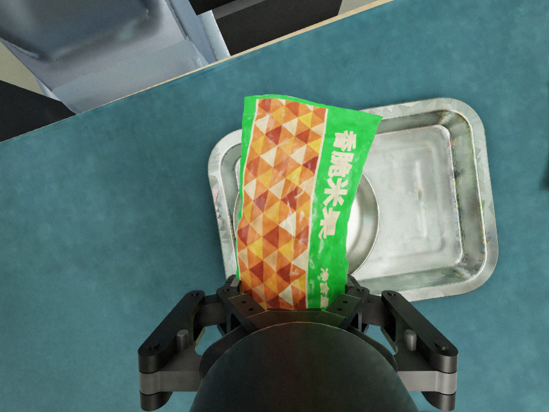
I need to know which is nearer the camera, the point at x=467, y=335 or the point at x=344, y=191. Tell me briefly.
That would be the point at x=344, y=191.
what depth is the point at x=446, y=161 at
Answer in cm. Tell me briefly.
22.7 cm, roughly.
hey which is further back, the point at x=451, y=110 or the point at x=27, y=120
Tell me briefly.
That's the point at x=27, y=120.
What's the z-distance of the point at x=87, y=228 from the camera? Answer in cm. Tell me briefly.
The point at x=87, y=228 sits about 25.2 cm away.
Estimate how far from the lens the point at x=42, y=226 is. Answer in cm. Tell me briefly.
Its depth is about 25.4 cm.
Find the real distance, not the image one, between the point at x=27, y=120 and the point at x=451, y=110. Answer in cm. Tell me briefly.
Close to 61.1 cm.
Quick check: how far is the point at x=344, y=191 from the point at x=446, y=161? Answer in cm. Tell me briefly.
Straight line: 14.4 cm.
